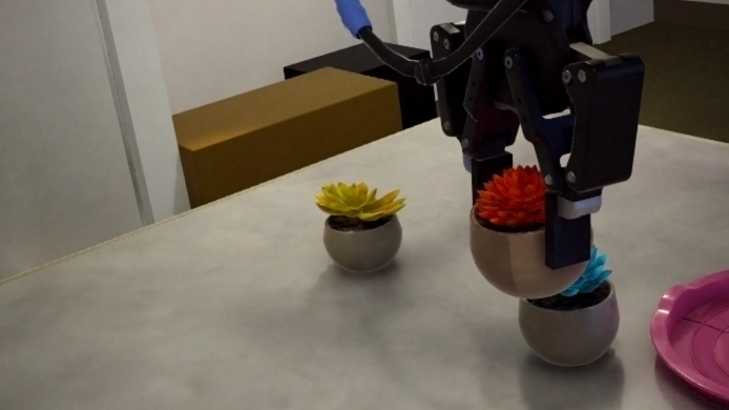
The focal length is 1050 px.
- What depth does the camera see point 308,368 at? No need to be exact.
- Roughly 68 cm from the viewpoint.
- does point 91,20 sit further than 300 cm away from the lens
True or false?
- false
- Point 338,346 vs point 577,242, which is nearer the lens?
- point 577,242
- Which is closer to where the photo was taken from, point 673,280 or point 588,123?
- point 588,123
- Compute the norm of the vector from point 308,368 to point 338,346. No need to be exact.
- Somewhere around 3 cm.
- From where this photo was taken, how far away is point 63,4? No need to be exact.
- The depth is 220 cm.
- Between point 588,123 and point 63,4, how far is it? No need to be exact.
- Just about 194 cm.
